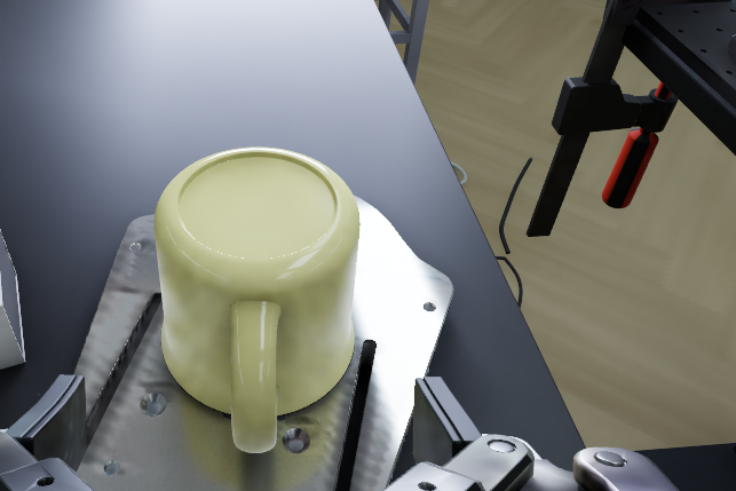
I need to center on pixel (50, 250). Shift left or right? Use a full sentence. Pixel (50, 250) lies to the gripper's left.
I need to center on pixel (302, 180). Shift left or right? Use a full sentence. Pixel (302, 180) lies to the gripper's right.
lateral/vertical alignment correction for the yellow cup located at (232, 235)
Use a full sentence. To point right at the yellow cup located at (232, 235), I need to shift 0.9 cm left and 3.3 cm up.
fingers to pixel (243, 435) how far
Use a full sentence. Measured at the fingertips, my distance to pixel (243, 435) is 6.1 cm.
Tell me how much farther the gripper must advance to line up with pixel (50, 250). Use a full sentence. The forward offset of pixel (50, 250) from the gripper's fingertips along the gripper's pointing direction is 21.3 cm.
The yellow cup located at (232, 235) — how far ahead of the fingertips along the approach axis? Use a full sentence. Along the gripper's pointing direction, the yellow cup located at (232, 235) lies ahead of the fingertips by 7.5 cm.
